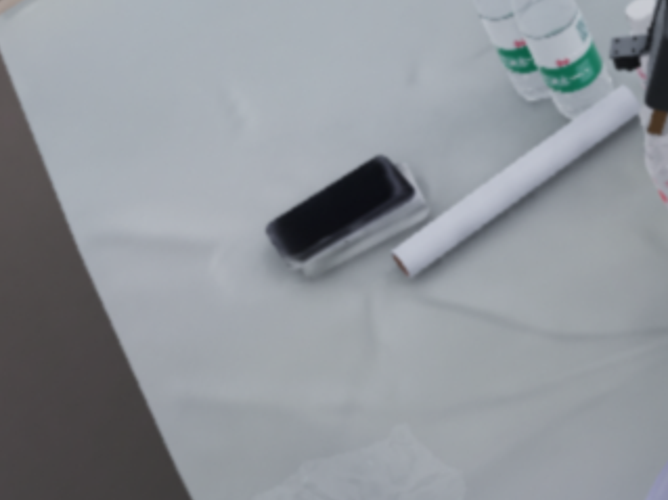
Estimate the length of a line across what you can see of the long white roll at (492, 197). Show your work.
True span ≈ 30.6 cm
Edge pixels: (399, 265), (634, 96)
Span in the image = sqrt((634 - 399)^2 + (265 - 96)^2) = 289 px
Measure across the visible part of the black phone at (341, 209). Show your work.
True span ≈ 15.6 cm
Edge pixels: (276, 249), (401, 173)
Span in the image = sqrt((401 - 276)^2 + (249 - 173)^2) = 146 px
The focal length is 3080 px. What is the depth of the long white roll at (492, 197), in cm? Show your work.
Depth = focal length * true span / span in the image = 3080 * 30.6 / 289 = 326.1 cm
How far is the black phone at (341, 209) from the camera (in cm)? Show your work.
Depth = focal length * true span / span in the image = 3080 * 15.6 / 146 = 329.1 cm
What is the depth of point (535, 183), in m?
3.202
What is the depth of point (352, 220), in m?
3.245
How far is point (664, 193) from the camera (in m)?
2.882
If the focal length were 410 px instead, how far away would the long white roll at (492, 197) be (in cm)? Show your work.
Depth = focal length * true span / span in the image = 410 * 30.6 / 289 = 43.4 cm
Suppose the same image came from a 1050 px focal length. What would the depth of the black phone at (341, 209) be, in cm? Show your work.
Depth = focal length * true span / span in the image = 1050 * 15.6 / 146 = 112.2 cm
